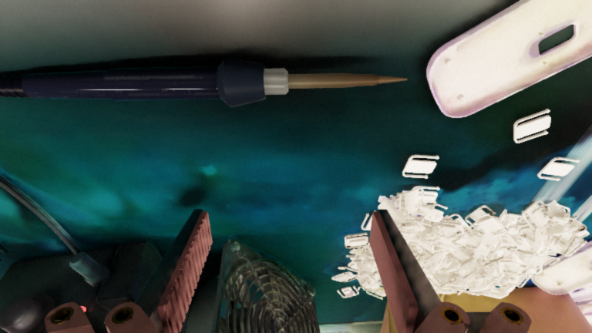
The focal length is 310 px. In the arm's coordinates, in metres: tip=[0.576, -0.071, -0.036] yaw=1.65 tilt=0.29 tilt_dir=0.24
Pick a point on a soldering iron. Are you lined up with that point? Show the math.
Soldering iron: pixel (259, 82)
Going straight down, the gripper lands at: (288, 156)
Error right in the image ~ -0.014 m
Error up in the image ~ 0.064 m
Image right, in the arm's axes = (cos(yaw), sin(yaw)) = (cos(1.65), sin(1.65)) = (-0.079, 0.997)
Image up, in the arm's axes = (-sin(yaw), cos(yaw)) = (-0.997, -0.079)
Move = error right * image right + error up * image up = -0.014 * (-0.079, 0.997) + 0.064 * (-0.997, -0.079) = (-0.063, -0.019) m
New position = tip + move = (0.576, -0.071) + (-0.063, -0.019) = (0.513, -0.090) m
Length of the move = sqrt((-0.063)**2 + (-0.019)**2) = 0.066 m
Lined up (within 0.02 m)? 0.066 >= 0.02, so no
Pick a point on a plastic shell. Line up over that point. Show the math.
Plastic shell: pixel (508, 55)
Going straight down, the gripper lands at: (288, 156)
Error right in the image ~ 0.115 m
Error up in the image ~ 0.067 m
Image right, in the arm's axes = (cos(yaw), sin(yaw)) = (cos(1.65), sin(1.65)) = (-0.079, 0.997)
Image up, in the arm's axes = (-sin(yaw), cos(yaw)) = (-0.997, -0.079)
Move = error right * image right + error up * image up = 0.115 * (-0.079, 0.997) + 0.067 * (-0.997, -0.079) = (-0.076, 0.109) m
New position = tip + move = (0.576, -0.071) + (-0.076, 0.109) = (0.500, 0.038) m
Length of the move = sqrt((-0.076)**2 + 0.109**2) = 0.133 m
Already lined up (within 0.02 m)? 0.133 >= 0.02, so no
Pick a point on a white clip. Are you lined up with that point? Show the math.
White clip: pixel (556, 171)
Going straight down, the gripper lands at: (288, 156)
Error right in the image ~ 0.188 m
Error up in the image ~ -0.018 m
Image right, in the arm's axes = (cos(yaw), sin(yaw)) = (cos(1.65), sin(1.65)) = (-0.079, 0.997)
Image up, in the arm's axes = (-sin(yaw), cos(yaw)) = (-0.997, -0.079)
Move = error right * image right + error up * image up = 0.188 * (-0.079, 0.997) + (-0.018) * (-0.997, -0.079) = (0.003, 0.189) m
New position = tip + move = (0.576, -0.071) + (0.003, 0.189) = (0.579, 0.118) m
Length of the move = sqrt(0.003**2 + 0.189**2) = 0.189 m
Lined up (within 0.02 m)? 0.189 >= 0.02, so no
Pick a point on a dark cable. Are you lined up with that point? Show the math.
Dark cable: pixel (44, 216)
Going straight down, the gripper lands at: (288, 156)
Error right in the image ~ -0.171 m
Error up in the image ~ -0.038 m
Image right, in the arm's axes = (cos(yaw), sin(yaw)) = (cos(1.65), sin(1.65)) = (-0.079, 0.997)
Image up, in the arm's axes = (-sin(yaw), cos(yaw)) = (-0.997, -0.079)
Move = error right * image right + error up * image up = -0.171 * (-0.079, 0.997) + (-0.038) * (-0.997, -0.079) = (0.051, -0.167) m
New position = tip + move = (0.576, -0.071) + (0.051, -0.167) = (0.627, -0.238) m
Length of the move = sqrt(0.051**2 + (-0.167)**2) = 0.175 m
Lined up (within 0.02 m)? 0.175 >= 0.02, so no
